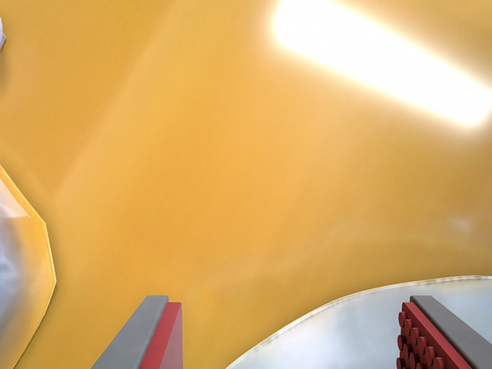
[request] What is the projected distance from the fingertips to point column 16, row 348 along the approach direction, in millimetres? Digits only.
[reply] 44
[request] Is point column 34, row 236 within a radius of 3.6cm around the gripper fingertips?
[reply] No.
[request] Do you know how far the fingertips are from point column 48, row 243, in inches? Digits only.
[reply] 3.5
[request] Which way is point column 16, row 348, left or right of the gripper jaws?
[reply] left
